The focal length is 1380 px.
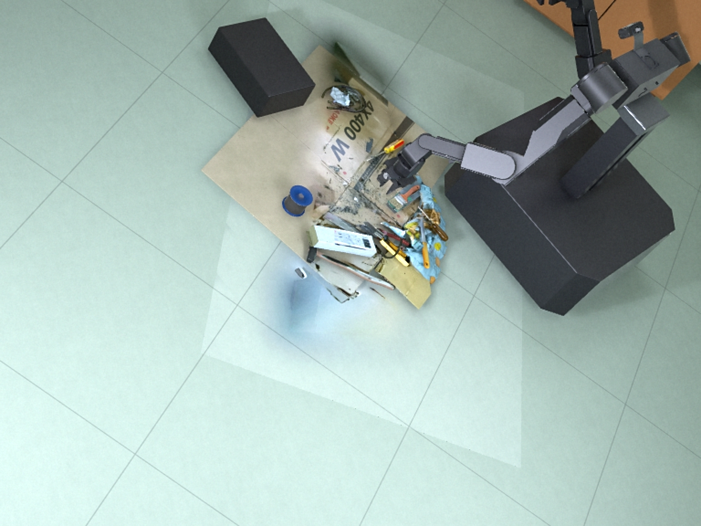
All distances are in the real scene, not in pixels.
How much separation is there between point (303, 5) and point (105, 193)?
4.052ft

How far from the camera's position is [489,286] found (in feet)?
14.522

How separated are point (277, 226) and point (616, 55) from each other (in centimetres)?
187.8

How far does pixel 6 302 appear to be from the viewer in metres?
3.559

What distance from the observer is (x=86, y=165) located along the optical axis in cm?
393.7

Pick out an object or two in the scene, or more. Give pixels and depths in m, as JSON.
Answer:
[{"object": "white electronic box", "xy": [340, 236], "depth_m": 4.161}, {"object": "blue patterned cloth", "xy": [433, 212], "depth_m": 4.420}, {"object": "tan cardboard sheet", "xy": [397, 278], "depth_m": 4.218}, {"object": "hammer", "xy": [366, 277], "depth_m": 4.154}]

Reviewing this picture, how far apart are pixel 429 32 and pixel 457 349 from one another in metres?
1.380

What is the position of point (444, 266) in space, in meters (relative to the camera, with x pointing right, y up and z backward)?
(0.300, -0.010, -4.383)

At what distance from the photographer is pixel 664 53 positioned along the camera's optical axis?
4252mm

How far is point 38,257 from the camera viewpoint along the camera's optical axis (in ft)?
12.083

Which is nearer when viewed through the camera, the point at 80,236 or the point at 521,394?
the point at 80,236

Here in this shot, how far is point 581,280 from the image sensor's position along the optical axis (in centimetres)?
429.8

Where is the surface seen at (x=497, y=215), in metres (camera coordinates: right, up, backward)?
(0.469, 0.152, -4.392)

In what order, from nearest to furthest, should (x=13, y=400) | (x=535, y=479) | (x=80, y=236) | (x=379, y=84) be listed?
(x=13, y=400) → (x=80, y=236) → (x=535, y=479) → (x=379, y=84)

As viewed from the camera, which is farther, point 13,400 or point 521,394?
point 521,394

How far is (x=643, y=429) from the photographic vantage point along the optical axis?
4381 millimetres

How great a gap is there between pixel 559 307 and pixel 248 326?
1091 mm

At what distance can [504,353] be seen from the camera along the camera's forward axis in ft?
14.061
